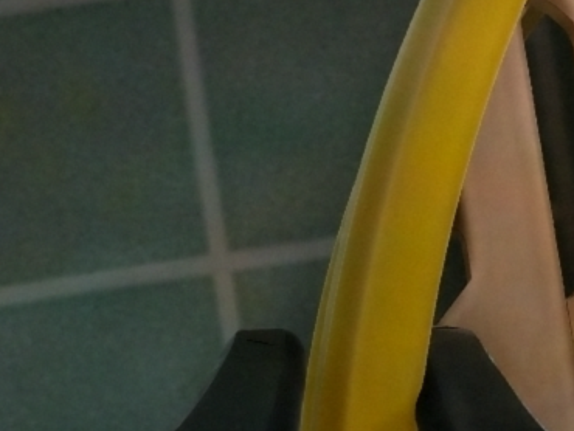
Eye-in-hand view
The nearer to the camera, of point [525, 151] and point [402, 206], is point [402, 206].
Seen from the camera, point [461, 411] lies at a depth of 10 cm.
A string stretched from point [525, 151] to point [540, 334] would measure 2 cm.
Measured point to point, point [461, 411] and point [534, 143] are 5 cm apart.
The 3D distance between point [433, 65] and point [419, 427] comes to 3 cm.
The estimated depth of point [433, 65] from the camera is 10 cm.
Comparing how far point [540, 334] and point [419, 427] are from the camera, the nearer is point [419, 427].
